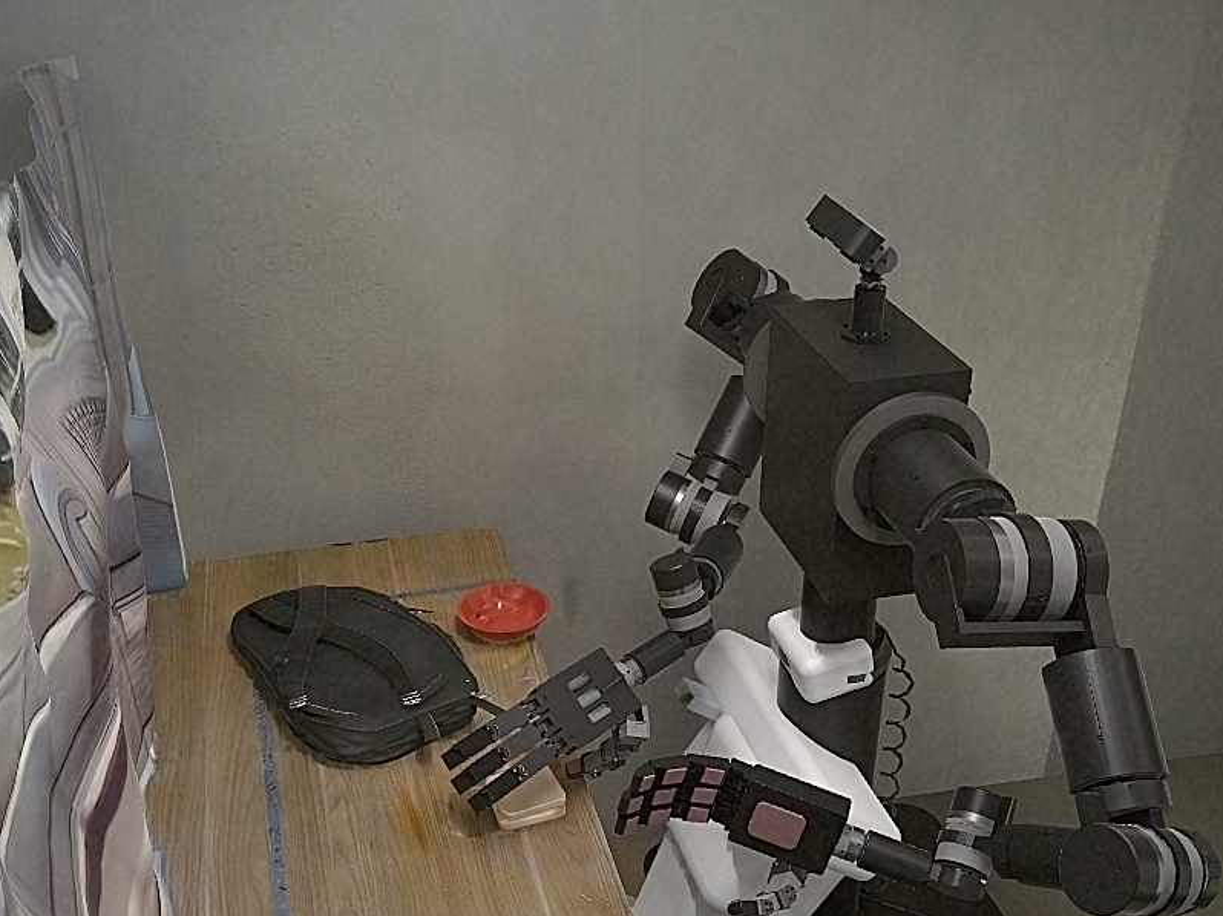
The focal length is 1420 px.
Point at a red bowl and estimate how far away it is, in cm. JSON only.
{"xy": [483, 608], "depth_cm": 255.8}
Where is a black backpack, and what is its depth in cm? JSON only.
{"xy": [382, 696], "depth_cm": 224.9}
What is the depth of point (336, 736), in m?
2.172
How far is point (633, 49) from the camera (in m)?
2.425
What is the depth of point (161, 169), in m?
2.383
